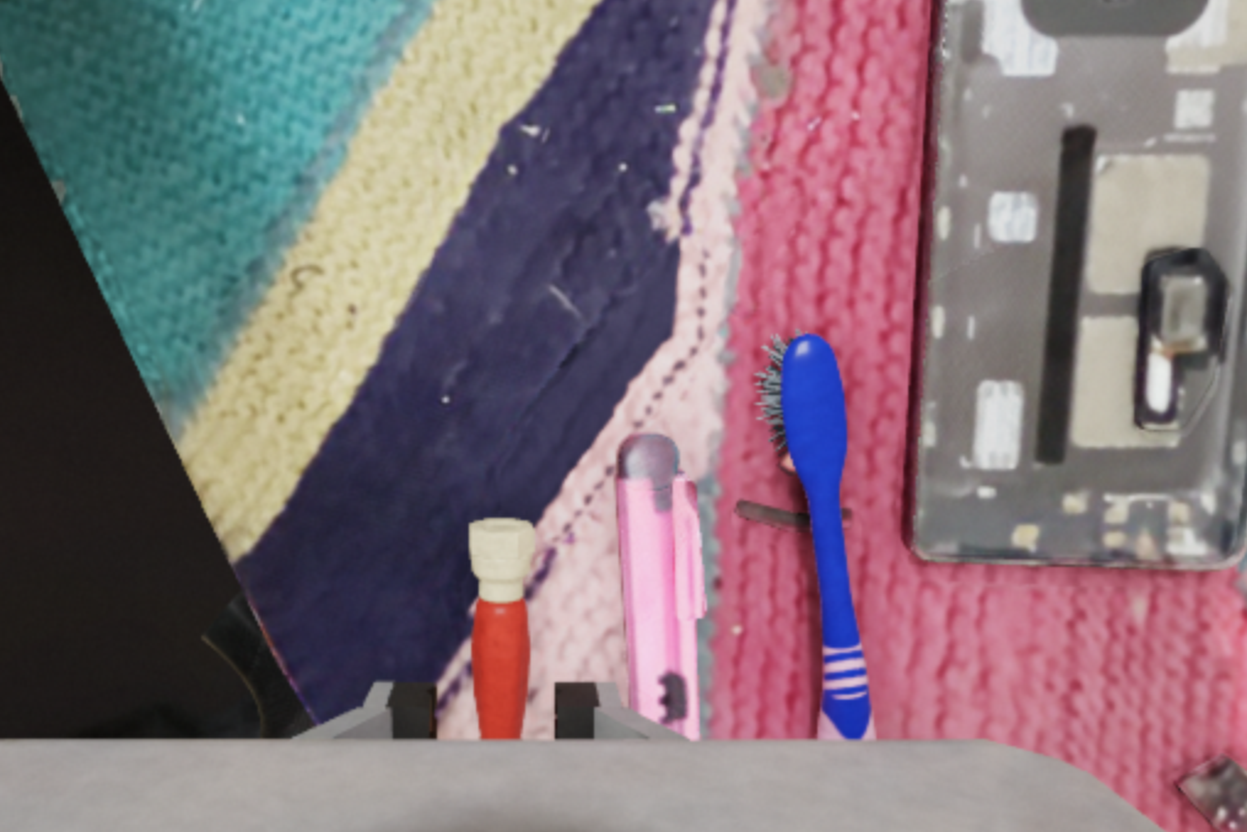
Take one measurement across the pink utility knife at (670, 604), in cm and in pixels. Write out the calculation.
Real span ≈ 1.9 cm
Edges: (623, 608), (704, 602)
Apparent span = sqrt((704 - 623)^2 + (608 - 602)^2) = 81 px
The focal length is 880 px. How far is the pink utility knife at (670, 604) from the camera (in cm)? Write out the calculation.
Distance = focal length * real span / apparent span = 880 * 1.9 / 81 = 20.6 cm
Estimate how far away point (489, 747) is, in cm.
15.3
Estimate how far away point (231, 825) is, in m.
0.130
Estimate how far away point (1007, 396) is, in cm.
20.3
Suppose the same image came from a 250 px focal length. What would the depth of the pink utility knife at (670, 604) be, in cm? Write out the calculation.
Distance = focal length * real span / apparent span = 250 * 1.9 / 81 = 5.9 cm
